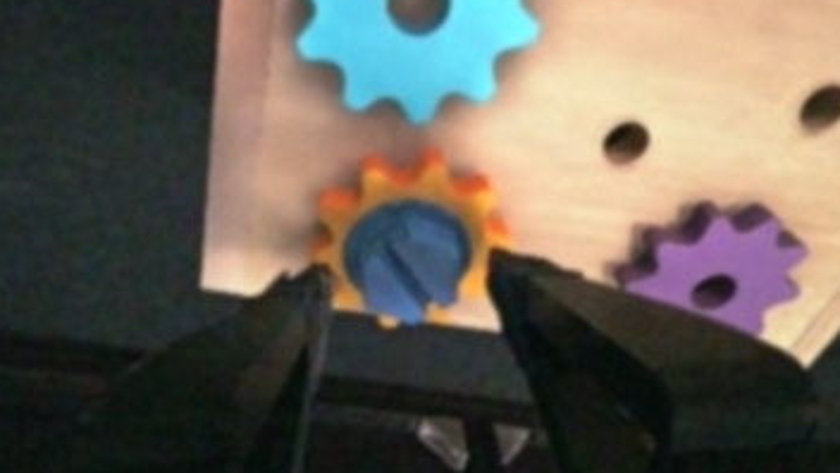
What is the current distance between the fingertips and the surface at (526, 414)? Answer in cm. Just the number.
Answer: 28.8
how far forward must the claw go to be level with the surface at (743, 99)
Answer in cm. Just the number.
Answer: 1.4
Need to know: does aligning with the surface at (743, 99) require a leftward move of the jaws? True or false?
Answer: False
